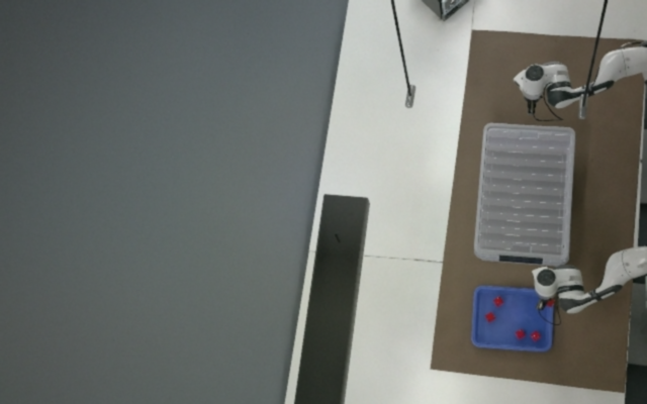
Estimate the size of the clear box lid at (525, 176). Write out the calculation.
Real span ~ 57.9 cm
Opposite edges: (521, 256), (529, 125)
Span in pixels = sqrt((529 - 521)**2 + (256 - 125)**2) = 131 px
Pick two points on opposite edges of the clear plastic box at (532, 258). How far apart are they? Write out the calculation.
Real span ~ 37.5 cm
Opposite edges: (476, 256), (568, 260)
Span in pixels = sqrt((568 - 476)**2 + (260 - 256)**2) = 92 px
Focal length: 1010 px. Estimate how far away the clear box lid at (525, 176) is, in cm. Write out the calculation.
Distance from the camera = focal length * real span / span in pixels = 1010 * 57.9 / 131 = 446.4 cm
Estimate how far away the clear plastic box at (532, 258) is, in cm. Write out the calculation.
Distance from the camera = focal length * real span / span in pixels = 1010 * 37.5 / 92 = 411.7 cm
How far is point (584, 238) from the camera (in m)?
4.36
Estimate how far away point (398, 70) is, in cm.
474.3
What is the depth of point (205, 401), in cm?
516.9
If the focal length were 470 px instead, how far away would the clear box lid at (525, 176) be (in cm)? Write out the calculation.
Distance from the camera = focal length * real span / span in pixels = 470 * 57.9 / 131 = 207.7 cm
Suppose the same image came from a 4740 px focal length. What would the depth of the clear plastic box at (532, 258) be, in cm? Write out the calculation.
Distance from the camera = focal length * real span / span in pixels = 4740 * 37.5 / 92 = 1932.1 cm
